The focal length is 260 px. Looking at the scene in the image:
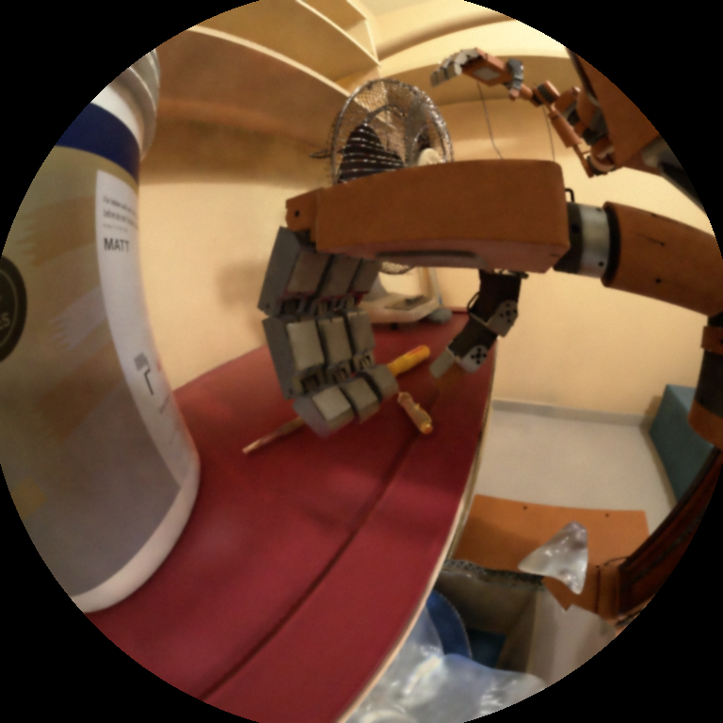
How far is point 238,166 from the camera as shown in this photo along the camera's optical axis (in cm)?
40.9

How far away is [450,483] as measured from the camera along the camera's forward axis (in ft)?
0.507

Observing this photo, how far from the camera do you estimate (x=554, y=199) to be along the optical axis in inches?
2.43

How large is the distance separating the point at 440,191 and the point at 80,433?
205 millimetres

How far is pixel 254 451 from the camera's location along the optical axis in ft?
0.731

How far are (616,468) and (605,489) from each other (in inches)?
7.32

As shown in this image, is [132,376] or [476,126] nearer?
[132,376]

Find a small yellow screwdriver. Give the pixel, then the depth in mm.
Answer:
(425, 425), 202 mm

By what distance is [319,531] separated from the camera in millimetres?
141

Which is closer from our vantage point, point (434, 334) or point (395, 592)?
point (395, 592)

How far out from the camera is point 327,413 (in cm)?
17.0

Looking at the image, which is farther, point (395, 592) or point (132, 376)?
point (132, 376)

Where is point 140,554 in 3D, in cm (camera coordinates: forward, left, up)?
(8.7, 14.1, -12.3)

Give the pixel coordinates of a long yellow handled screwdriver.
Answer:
(402, 361)

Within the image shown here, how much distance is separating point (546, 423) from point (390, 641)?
5.505ft

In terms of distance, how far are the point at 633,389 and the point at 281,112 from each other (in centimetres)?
204.9

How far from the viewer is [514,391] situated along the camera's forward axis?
55.57 inches

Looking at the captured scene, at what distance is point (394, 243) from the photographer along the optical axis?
10.9 cm

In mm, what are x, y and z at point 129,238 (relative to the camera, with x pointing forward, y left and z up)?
(117, 166, 88)
